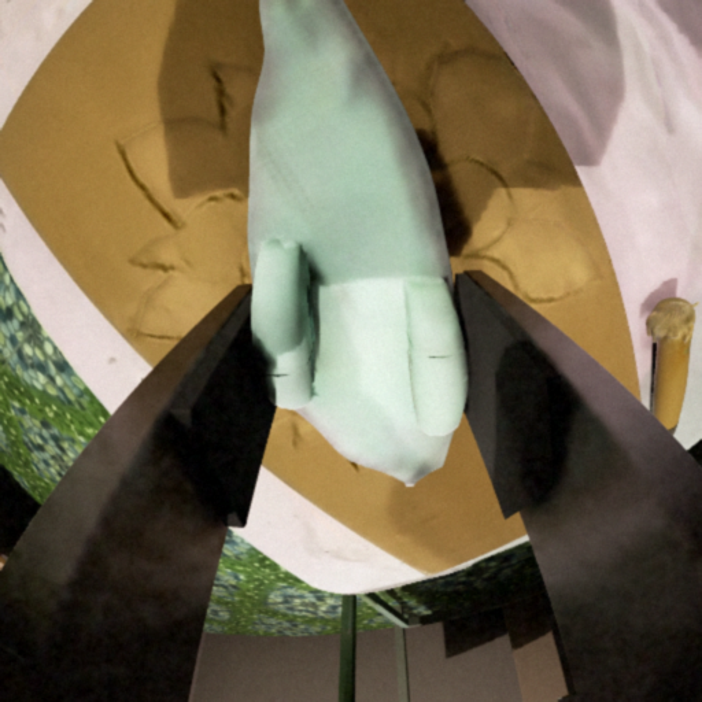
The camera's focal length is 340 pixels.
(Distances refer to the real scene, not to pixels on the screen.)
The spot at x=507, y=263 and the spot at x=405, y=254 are 63 mm apart.
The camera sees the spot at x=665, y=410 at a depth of 142 mm.
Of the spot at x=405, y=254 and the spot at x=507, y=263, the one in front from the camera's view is the spot at x=405, y=254.
